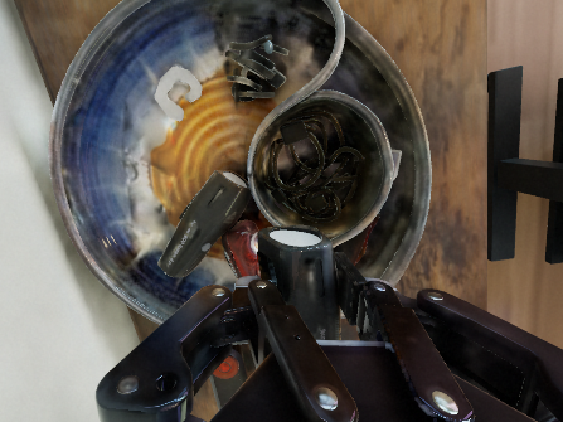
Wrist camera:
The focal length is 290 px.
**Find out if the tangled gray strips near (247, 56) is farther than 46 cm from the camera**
No

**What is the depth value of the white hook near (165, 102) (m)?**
~0.214 m

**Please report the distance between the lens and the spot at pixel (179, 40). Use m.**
~0.200 m

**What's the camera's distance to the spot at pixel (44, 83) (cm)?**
~21.7 cm

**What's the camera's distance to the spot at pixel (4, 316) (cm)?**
~15.1 cm

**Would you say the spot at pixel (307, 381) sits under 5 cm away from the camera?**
No

